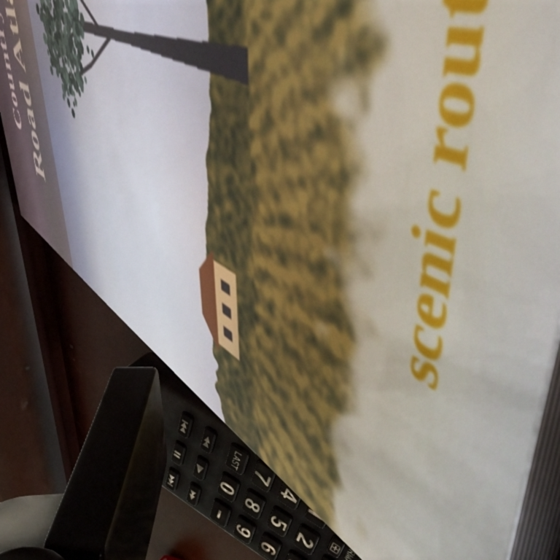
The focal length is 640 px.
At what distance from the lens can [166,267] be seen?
137mm

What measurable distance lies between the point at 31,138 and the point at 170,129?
104mm

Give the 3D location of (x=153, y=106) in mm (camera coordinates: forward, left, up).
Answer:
(120, 24, 33)

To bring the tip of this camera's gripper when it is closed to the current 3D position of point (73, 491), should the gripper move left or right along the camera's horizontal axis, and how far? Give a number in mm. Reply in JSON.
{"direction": "left", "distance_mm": 35}

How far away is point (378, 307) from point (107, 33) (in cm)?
8.5

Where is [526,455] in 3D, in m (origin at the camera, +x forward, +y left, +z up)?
(0.070, -0.027, -0.019)

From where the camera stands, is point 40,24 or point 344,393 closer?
point 344,393

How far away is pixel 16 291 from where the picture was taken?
10.42 inches

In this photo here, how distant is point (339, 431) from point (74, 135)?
4.26 inches

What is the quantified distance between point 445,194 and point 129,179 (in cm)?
8.9

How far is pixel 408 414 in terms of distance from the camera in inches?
3.31

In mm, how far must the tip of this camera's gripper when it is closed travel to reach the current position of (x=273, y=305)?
22

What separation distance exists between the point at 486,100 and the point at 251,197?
1.83 inches

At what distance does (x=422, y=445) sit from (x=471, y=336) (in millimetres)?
20

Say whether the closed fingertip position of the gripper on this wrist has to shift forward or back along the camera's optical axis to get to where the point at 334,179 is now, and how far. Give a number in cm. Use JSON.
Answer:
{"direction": "back", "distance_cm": 3.1}

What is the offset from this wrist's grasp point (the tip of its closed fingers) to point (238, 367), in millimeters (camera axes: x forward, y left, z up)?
(7, 17, 4)

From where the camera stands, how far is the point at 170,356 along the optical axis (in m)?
0.150

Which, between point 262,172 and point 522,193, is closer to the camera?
point 522,193

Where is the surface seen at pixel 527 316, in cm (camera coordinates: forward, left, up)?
(6.5, -2.5, -0.4)

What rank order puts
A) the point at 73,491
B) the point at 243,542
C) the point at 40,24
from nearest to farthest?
the point at 73,491
the point at 40,24
the point at 243,542

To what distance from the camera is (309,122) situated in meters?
0.084

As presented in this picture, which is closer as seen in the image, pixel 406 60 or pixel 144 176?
pixel 406 60

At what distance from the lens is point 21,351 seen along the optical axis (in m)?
0.277

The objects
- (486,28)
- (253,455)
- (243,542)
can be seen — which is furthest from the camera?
(243,542)

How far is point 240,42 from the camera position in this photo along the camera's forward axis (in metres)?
0.092

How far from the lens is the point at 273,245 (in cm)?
10.0

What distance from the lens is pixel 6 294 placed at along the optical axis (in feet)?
0.866
